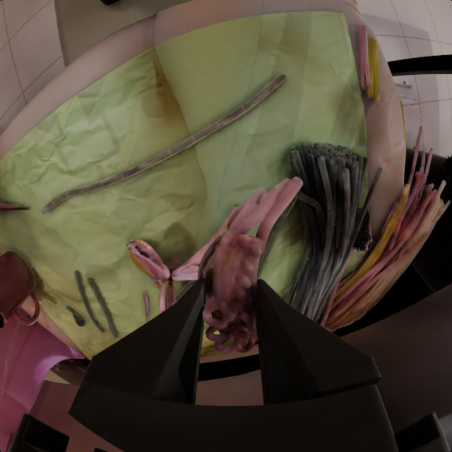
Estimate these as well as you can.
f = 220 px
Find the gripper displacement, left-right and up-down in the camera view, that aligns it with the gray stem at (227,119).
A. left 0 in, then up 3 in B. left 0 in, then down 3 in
A. left 0 in, then up 3 in
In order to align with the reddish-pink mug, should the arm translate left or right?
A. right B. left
B. left
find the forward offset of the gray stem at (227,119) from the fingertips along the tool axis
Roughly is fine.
4 in.
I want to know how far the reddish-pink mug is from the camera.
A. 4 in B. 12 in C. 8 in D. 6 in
C. 8 in
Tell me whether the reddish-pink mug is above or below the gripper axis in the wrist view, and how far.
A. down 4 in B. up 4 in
A. down 4 in
